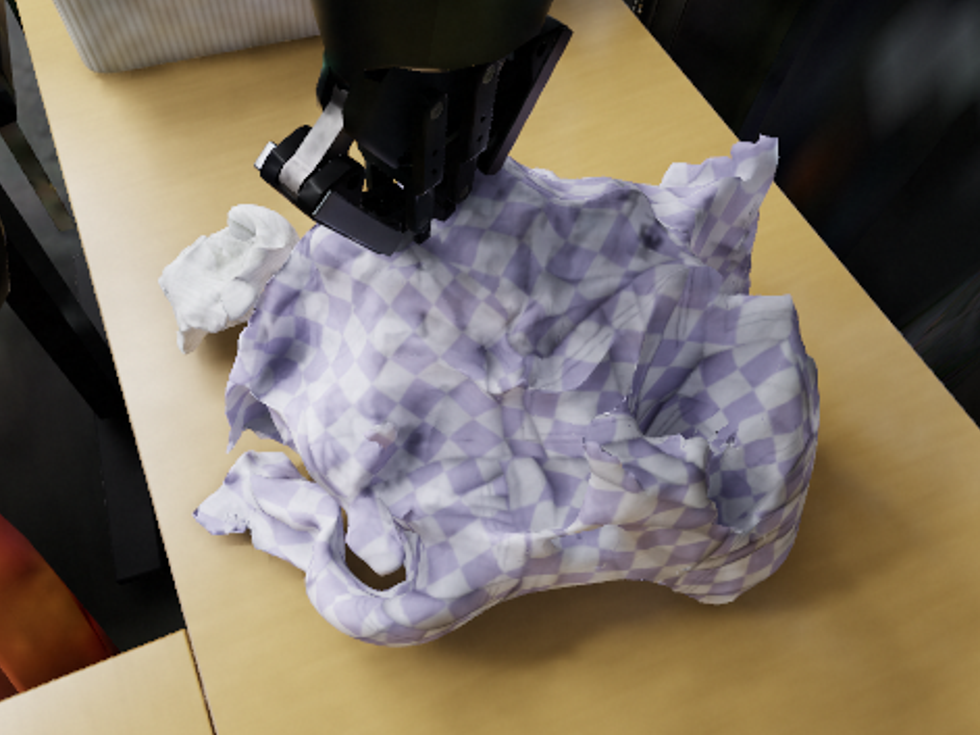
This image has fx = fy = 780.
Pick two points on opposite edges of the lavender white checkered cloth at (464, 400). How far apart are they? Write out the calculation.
Real span ≈ 27.3 cm
Edge pixels: (229, 432), (808, 354)
Span in the image = √((808 − 229)² + (432 − 354)²) = 584 px
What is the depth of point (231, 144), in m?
0.567
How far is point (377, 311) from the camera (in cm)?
32.8
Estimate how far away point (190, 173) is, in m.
0.554
